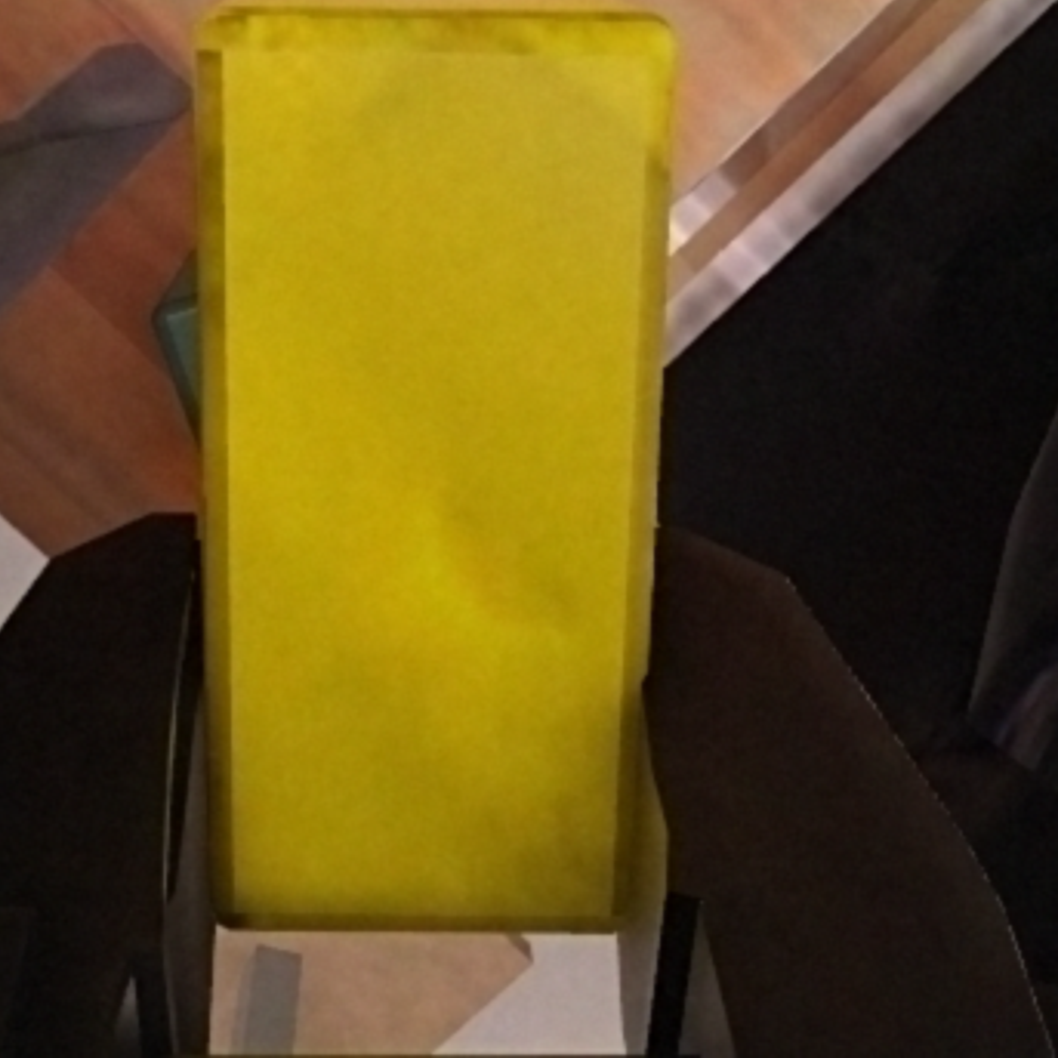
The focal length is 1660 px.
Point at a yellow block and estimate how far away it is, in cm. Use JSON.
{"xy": [473, 374], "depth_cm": 9.9}
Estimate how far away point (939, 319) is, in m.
0.498
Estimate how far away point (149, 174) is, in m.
0.194
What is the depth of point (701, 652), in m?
0.107
